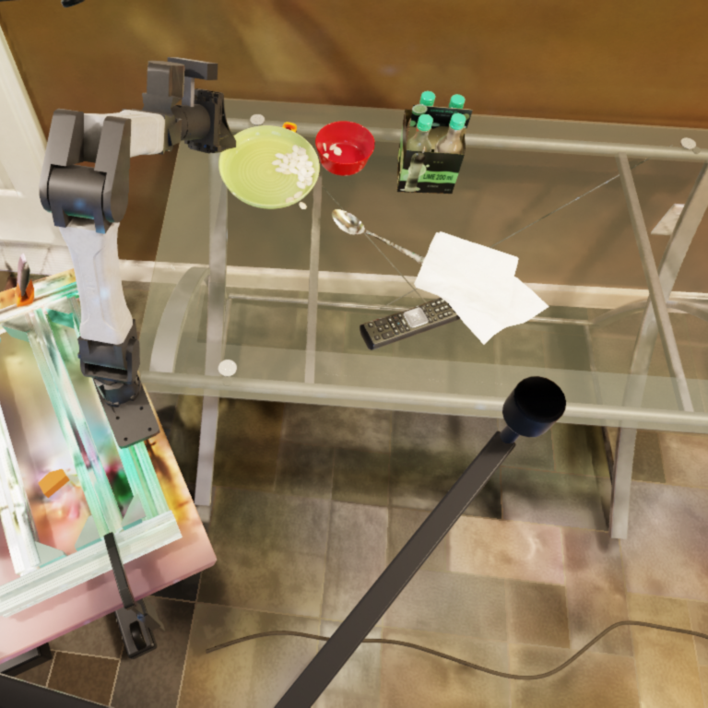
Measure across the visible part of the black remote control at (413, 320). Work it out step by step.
Actual size ≈ 16.9 cm
Edge pixels: (363, 338), (452, 308)
Size in pixels = √((452 − 363)² + (338 − 308)²) = 94 px
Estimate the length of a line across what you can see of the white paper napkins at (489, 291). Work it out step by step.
Actual size ≈ 22.7 cm
Edge pixels: (431, 242), (524, 321)
Size in pixels = √((524 − 431)² + (321 − 242)²) = 122 px
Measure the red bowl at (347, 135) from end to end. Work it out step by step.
Actual size ≈ 11.8 cm
Edge pixels: (330, 172), (355, 122)
Size in pixels = √((355 − 330)² + (172 − 122)²) = 56 px
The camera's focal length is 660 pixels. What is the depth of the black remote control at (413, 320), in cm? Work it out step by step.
Depth = focal length × actual size ÷ size in pixels = 660 × 16.9 ÷ 94 = 118.7 cm
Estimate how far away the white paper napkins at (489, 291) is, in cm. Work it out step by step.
Depth = focal length × actual size ÷ size in pixels = 660 × 22.7 ÷ 122 = 122.8 cm
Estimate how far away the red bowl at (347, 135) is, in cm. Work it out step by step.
Depth = focal length × actual size ÷ size in pixels = 660 × 11.8 ÷ 56 = 139.1 cm
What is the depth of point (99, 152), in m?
0.784
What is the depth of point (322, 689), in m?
0.483
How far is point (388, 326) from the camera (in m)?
1.131
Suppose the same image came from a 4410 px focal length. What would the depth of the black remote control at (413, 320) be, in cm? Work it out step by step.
Depth = focal length × actual size ÷ size in pixels = 4410 × 16.9 ÷ 94 = 792.9 cm
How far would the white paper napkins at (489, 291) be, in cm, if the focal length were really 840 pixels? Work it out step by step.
Depth = focal length × actual size ÷ size in pixels = 840 × 22.7 ÷ 122 = 156.3 cm
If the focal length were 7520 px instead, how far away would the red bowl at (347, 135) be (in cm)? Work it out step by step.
Depth = focal length × actual size ÷ size in pixels = 7520 × 11.8 ÷ 56 = 1584.6 cm
